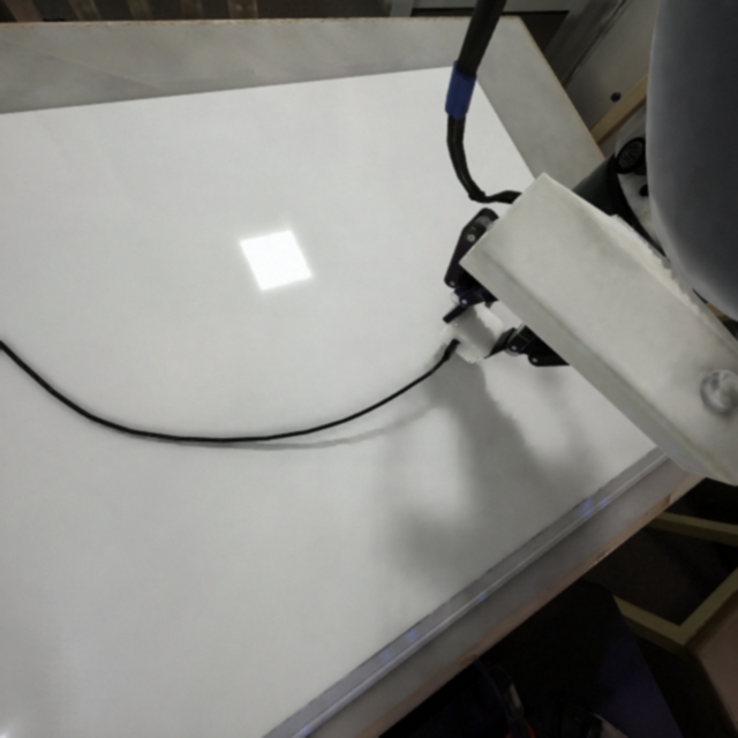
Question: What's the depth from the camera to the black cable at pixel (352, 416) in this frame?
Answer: 27.4 cm.

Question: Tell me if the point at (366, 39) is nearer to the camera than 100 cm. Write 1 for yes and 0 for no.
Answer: 1

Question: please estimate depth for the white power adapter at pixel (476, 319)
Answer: 28.8 cm.

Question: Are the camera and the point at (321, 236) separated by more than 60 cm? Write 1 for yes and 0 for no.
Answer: 0

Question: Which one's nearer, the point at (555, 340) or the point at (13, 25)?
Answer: The point at (555, 340).

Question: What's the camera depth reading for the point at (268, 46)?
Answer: 39.3 cm.

